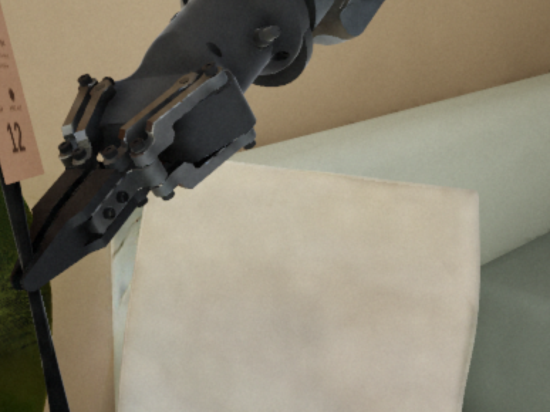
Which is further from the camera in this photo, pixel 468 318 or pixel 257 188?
pixel 257 188

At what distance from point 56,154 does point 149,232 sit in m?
0.445

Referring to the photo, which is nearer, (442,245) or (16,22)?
(442,245)

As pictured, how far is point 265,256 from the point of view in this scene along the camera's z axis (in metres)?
1.194

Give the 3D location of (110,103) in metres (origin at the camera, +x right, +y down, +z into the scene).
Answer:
(-0.076, -0.048, 0.434)

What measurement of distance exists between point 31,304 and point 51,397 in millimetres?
41

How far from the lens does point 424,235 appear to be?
1.157 m

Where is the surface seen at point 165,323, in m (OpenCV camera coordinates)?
(-0.143, 0.154, 1.225)

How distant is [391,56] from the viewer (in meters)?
2.263

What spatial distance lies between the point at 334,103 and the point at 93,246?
179.5 cm

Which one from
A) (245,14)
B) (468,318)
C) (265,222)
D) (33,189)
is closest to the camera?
(245,14)

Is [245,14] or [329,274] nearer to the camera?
[245,14]

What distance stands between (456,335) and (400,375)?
85 mm

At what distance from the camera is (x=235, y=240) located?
120.7 centimetres

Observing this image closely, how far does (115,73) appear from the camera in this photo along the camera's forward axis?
1661 millimetres

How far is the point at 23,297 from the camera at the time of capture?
424 mm

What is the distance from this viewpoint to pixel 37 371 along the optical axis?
1.393ft

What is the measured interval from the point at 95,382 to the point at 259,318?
2.396 ft

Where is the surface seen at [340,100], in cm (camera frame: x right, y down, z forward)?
(15.0, -24.3, 215.9)

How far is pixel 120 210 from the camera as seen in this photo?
38.8cm

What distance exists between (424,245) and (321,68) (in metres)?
0.995

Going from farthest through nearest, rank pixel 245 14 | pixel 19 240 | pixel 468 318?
1. pixel 468 318
2. pixel 245 14
3. pixel 19 240

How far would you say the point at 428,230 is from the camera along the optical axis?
115.8 centimetres
